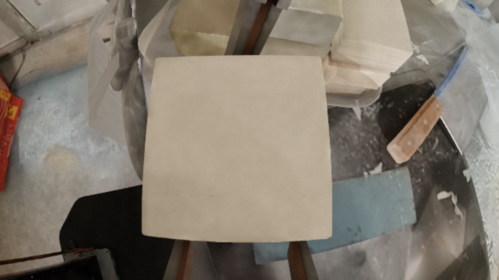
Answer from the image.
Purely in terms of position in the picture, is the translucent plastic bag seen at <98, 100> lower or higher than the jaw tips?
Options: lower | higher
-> higher
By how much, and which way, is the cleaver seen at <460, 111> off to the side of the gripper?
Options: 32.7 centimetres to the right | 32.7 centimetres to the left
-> 32.7 centimetres to the right
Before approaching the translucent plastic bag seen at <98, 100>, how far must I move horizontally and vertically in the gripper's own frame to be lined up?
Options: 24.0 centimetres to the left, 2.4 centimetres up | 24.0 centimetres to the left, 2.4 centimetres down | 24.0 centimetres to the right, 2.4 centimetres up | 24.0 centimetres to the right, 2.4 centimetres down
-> 24.0 centimetres to the left, 2.4 centimetres down
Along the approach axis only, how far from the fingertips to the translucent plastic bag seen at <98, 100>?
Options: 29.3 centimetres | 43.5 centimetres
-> 29.3 centimetres
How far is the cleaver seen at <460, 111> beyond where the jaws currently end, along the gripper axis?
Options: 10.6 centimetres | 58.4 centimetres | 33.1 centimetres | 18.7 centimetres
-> 18.7 centimetres
